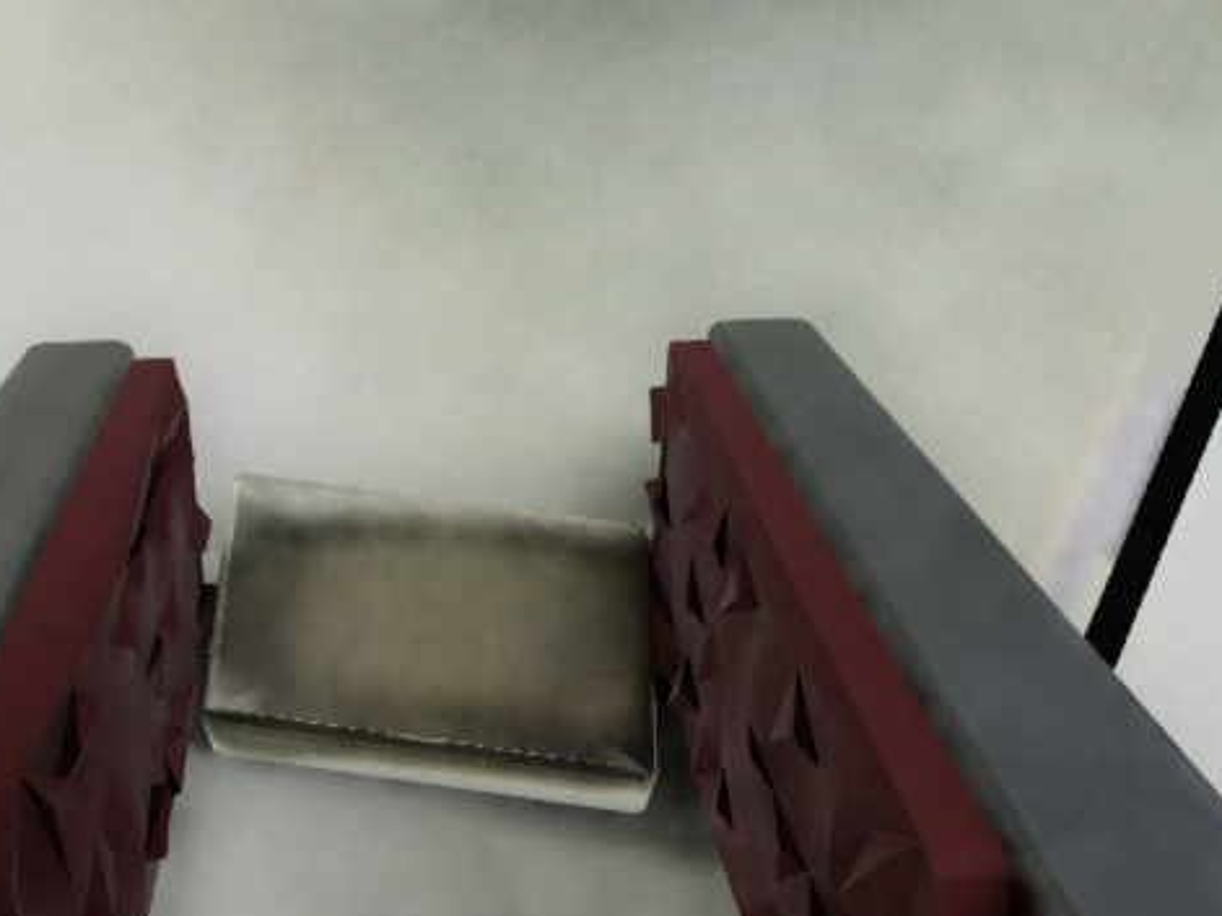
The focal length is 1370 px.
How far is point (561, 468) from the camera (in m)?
0.082
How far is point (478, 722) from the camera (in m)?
0.069
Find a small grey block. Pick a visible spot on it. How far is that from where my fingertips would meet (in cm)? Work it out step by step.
Where the fingertips would meet: at (427, 492), depth ≈ 7.3 cm
Small grey block: at (489, 668), depth ≈ 7.0 cm
Ahead = object depth - fingertip depth = 7.0 - 7.3 = -0.3 cm
Right of the fingertips ≈ 0.3 cm
Down from the fingertips ≈ 0.9 cm
Total distance = √(ahead² + right² + down²) = √((-0.3)² + 0.3² + 0.9²) = 1.0 cm
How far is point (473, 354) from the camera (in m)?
0.086
